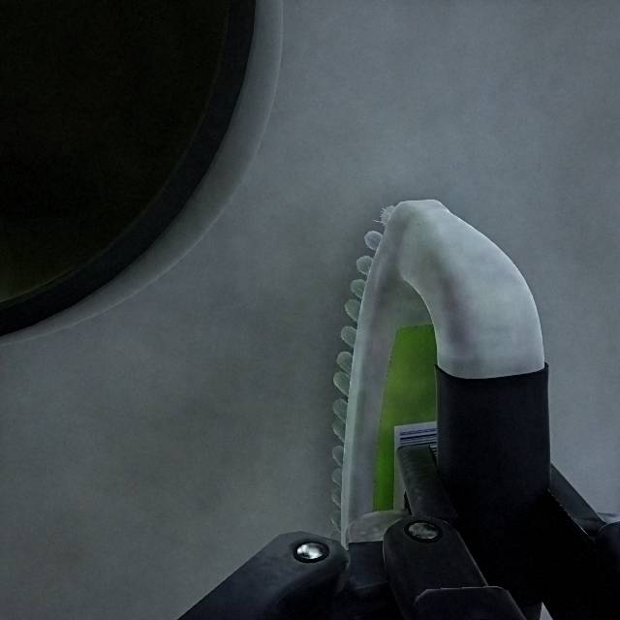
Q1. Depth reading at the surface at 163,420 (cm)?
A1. 21.2 centimeters.

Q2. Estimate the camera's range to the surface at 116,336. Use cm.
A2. 20.5 centimeters.

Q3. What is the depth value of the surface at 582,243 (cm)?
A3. 22.3 centimeters.

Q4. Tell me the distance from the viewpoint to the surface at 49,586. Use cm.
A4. 21.7 centimeters.

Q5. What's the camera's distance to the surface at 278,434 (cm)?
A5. 21.9 centimeters.

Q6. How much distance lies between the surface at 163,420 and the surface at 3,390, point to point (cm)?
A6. 4.4 centimeters.

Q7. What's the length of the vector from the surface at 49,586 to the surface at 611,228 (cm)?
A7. 19.7 centimeters.

